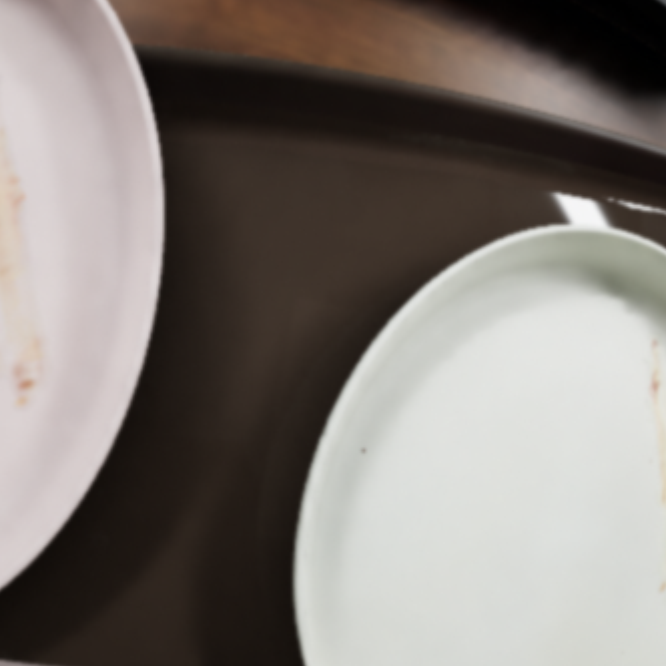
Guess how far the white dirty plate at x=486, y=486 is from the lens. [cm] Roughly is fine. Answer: 17
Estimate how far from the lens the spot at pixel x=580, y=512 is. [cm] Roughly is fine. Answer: 18
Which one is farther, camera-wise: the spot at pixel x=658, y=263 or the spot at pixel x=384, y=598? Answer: spot at pixel x=658, y=263
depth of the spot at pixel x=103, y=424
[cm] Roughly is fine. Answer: 12
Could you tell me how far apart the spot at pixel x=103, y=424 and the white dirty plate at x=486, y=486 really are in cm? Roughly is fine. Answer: 10
